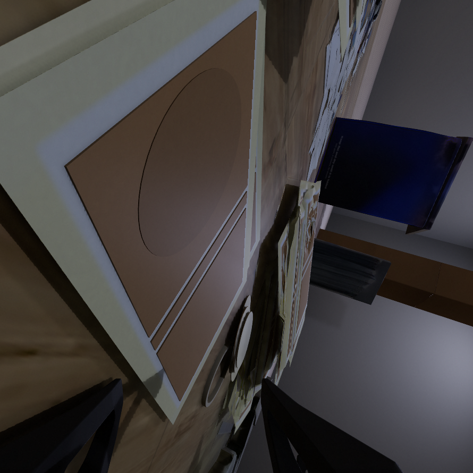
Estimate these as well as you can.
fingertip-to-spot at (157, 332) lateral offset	left by 2 cm
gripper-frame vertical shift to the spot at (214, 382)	down by 18 cm
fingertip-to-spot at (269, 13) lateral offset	right by 5 cm
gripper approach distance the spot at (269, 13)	9 cm
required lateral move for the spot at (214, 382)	right
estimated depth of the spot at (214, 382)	43 cm
